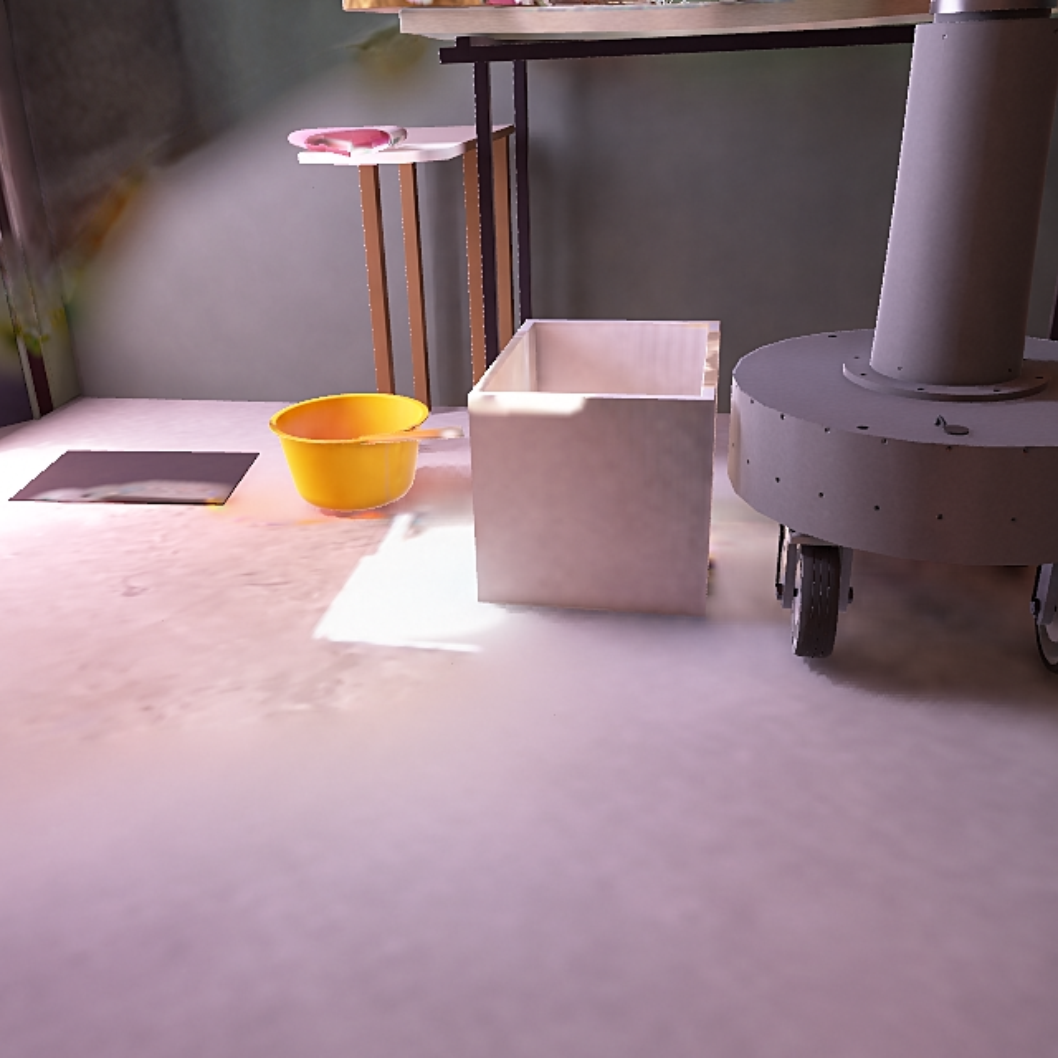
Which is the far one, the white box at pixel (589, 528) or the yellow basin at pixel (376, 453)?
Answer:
The yellow basin.
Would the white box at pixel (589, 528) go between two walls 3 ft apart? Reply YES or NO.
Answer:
YES.
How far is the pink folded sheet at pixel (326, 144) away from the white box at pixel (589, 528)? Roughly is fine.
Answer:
2 ft.
